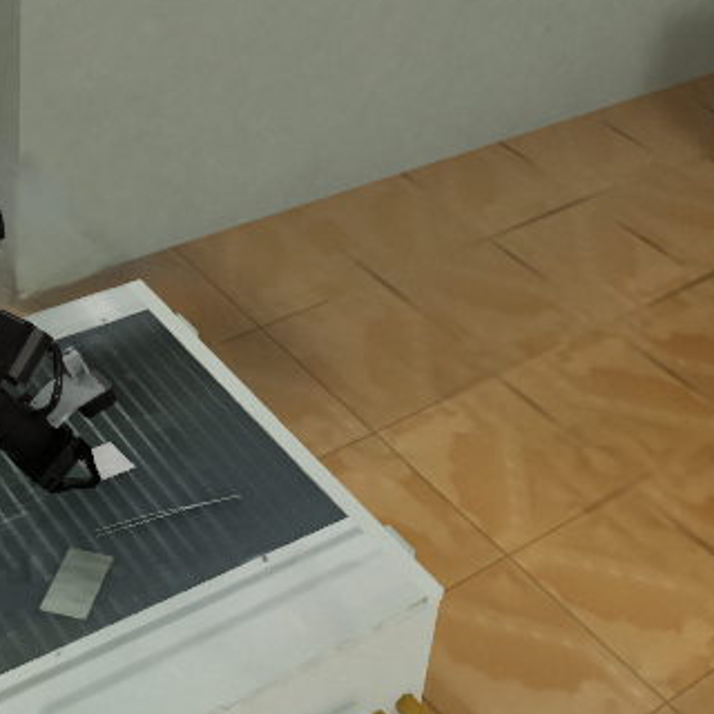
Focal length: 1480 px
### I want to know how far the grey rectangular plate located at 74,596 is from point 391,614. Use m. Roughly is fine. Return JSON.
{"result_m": 0.3}

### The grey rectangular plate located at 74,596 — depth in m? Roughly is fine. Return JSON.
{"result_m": 1.6}

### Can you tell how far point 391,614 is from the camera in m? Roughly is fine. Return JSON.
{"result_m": 1.6}

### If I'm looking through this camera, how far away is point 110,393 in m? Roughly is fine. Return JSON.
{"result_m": 1.6}

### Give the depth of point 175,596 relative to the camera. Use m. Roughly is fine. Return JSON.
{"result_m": 1.6}

